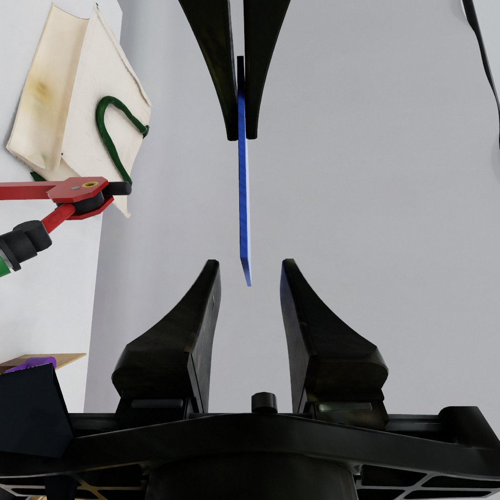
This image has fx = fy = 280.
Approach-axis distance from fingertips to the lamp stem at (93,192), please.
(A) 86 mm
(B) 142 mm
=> B
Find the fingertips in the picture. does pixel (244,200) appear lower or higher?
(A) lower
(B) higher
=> B
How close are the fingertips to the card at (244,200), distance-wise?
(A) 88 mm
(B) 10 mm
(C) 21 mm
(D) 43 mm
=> D
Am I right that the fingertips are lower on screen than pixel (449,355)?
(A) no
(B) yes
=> A
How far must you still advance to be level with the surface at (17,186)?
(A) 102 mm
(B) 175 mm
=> B
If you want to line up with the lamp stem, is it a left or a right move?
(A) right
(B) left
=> B
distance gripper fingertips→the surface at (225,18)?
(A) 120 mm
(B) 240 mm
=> A
